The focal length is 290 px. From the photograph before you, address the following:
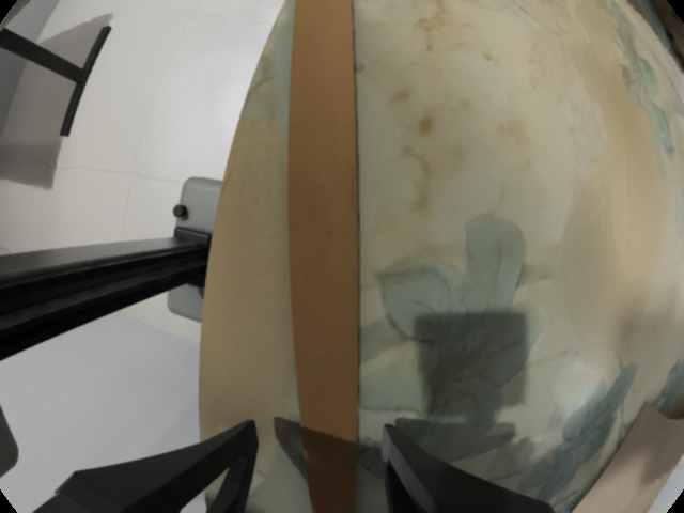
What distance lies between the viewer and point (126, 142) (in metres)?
0.962

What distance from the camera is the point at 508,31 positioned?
91 mm

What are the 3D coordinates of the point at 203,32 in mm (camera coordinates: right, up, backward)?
(-632, 1022, -909)

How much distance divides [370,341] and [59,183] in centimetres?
184.2

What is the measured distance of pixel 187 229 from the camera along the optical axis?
724mm

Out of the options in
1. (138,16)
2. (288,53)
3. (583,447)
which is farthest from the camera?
(138,16)

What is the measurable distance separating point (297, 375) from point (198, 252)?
663mm

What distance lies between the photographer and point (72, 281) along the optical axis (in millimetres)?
265

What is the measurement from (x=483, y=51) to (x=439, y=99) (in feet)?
0.126

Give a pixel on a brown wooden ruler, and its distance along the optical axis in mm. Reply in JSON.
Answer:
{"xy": [316, 42], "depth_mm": 91}

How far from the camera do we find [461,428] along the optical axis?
110 millimetres

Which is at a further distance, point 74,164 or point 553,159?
point 74,164

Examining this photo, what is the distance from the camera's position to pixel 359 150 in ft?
0.323

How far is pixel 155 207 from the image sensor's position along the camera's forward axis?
99.3cm

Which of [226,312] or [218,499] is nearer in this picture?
[218,499]

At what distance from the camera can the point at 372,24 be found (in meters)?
0.092

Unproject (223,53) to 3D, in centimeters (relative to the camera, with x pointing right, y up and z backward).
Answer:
(-50.1, 86.0, -92.5)

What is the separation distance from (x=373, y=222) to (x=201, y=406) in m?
0.116
